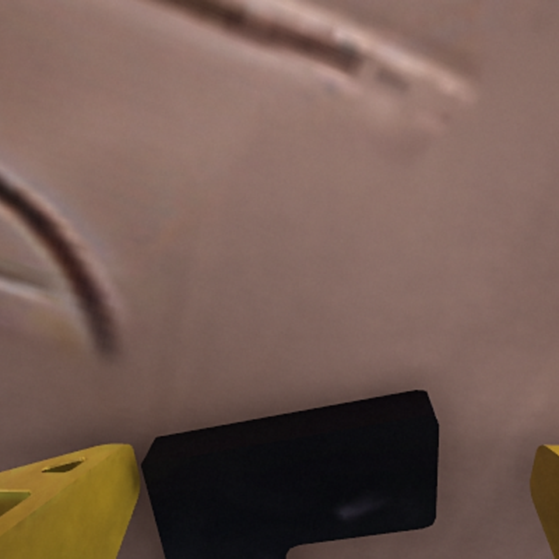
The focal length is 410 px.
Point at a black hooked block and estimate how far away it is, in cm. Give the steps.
Position in the image: (259, 492)
Endpoints: (152, 510), (438, 458)
Span in pixels = √((438 - 152)² + (510 - 458)²) = 291 px
True span ≈ 6.3 cm
Depth = focal length × true span / span in pixels = 410 × 6.3 / 291 = 8.9 cm
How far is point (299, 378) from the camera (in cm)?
8.7
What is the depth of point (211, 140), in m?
0.069
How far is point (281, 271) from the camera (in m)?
0.078
